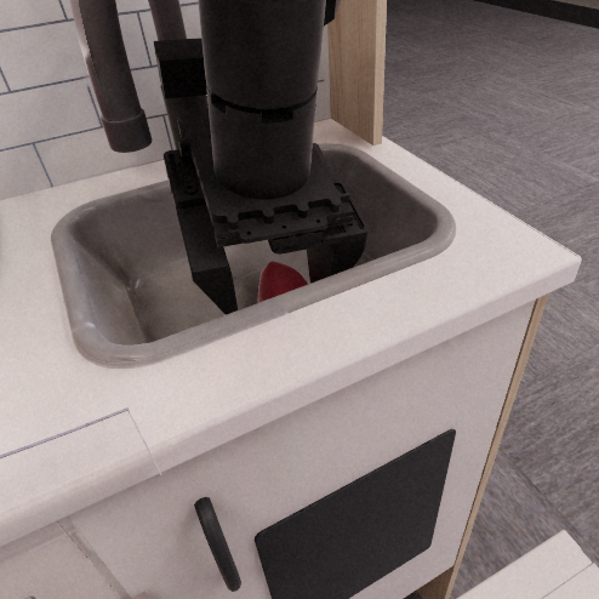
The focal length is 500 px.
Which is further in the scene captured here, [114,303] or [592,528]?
[592,528]

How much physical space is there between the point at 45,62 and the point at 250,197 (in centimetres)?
19.9

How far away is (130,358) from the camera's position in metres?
0.250

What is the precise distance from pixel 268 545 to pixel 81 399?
164 mm

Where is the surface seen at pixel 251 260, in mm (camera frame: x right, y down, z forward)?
(-40, -33, 421)

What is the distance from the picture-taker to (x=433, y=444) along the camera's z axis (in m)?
0.356

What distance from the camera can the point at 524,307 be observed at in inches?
12.14

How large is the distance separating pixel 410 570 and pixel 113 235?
431mm

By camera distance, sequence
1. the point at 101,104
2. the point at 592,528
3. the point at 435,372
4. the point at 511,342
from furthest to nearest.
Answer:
the point at 592,528, the point at 511,342, the point at 435,372, the point at 101,104

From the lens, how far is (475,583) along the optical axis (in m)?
0.741

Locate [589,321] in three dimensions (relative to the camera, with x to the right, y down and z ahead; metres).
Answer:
(0.672, 0.052, 1.126)

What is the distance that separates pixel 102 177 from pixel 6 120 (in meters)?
0.074

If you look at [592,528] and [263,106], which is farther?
[592,528]

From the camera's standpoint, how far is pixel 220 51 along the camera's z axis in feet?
0.731

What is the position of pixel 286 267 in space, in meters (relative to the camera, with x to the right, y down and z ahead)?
(-0.009, -0.022, 0.346)

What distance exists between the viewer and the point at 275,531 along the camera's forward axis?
0.321 meters

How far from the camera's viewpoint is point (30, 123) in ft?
1.227

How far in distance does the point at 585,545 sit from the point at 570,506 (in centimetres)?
6.3

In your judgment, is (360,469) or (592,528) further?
(592,528)

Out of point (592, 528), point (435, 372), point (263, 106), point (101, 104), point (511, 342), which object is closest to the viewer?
point (263, 106)

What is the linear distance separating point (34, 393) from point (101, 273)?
0.130 metres

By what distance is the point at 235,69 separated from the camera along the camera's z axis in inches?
8.86

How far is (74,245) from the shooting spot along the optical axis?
337 mm
